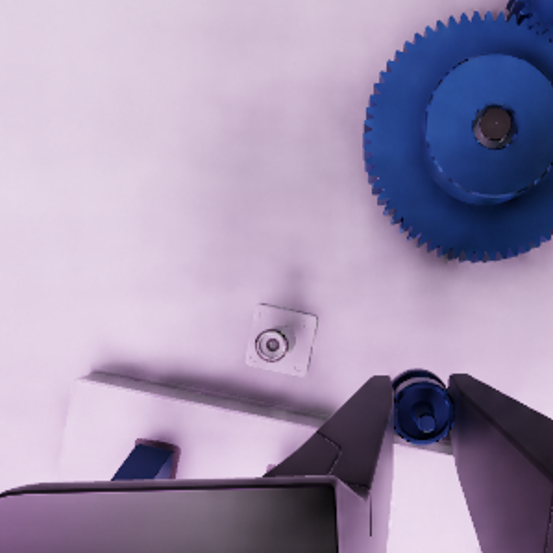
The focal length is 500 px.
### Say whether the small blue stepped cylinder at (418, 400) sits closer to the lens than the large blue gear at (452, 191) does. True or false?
True

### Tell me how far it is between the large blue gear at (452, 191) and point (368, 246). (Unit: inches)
Approx. 1.1in

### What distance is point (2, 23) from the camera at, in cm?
Approx. 16.1cm

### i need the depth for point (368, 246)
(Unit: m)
Approx. 0.141m

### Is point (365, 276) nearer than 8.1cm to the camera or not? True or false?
False

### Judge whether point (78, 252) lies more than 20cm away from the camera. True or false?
False

